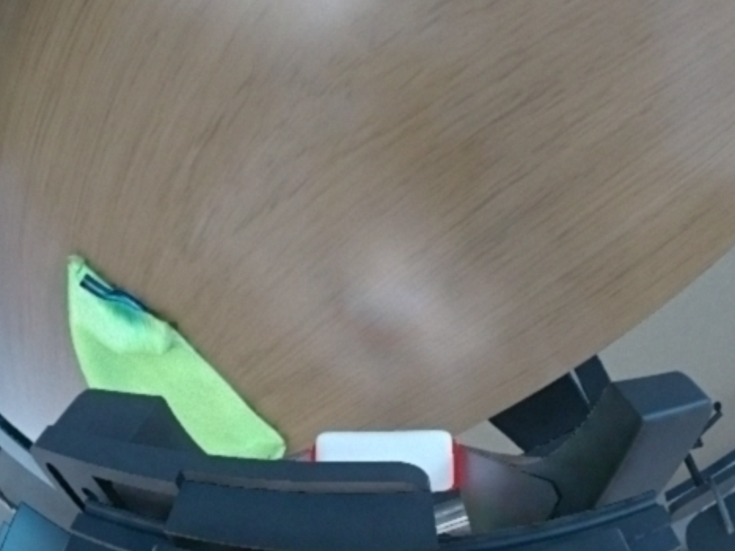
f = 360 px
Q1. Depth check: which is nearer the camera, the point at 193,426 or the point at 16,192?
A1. the point at 16,192

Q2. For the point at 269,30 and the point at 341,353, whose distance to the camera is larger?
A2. the point at 341,353

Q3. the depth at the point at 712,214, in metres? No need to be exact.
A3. 0.12 metres

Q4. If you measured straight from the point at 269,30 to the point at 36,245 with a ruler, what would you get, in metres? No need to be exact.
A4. 0.18 metres

